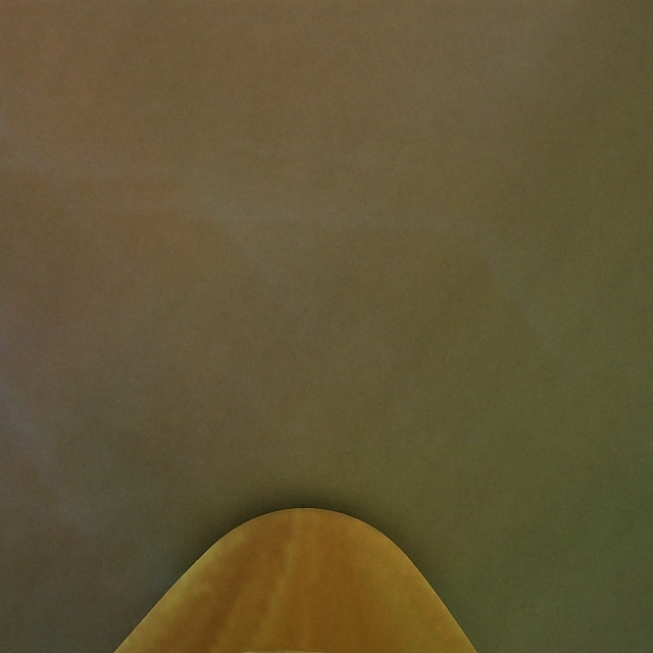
Range to point column 264, row 395?

The z-distance from the camera to point column 264, row 395 is 154 millimetres.

Point column 264, row 395 is how far from point column 157, row 576?

The distance from point column 157, row 576 to point column 264, row 395 is 45 millimetres.

How far does point column 468, row 5 sit from point column 536, row 626?

The vector from point column 536, row 626 to point column 468, row 5 has a length of 130 millimetres.

How far away does point column 242, row 544 sit from the point where this was shot?

From where the picture was taken, point column 242, row 544 is about 124 millimetres away.

What's the distance from my viewpoint to point column 529, row 595?

Point column 529, row 595 is at a depth of 157 millimetres.

how far between point column 485, row 246 and point column 529, row 595

The straight-line distance between point column 485, row 246 and point column 529, row 595 is 75 millimetres.

Work out how far point column 536, row 626 is from the camera's viewpoint.

Point column 536, row 626 sits 157 millimetres from the camera.

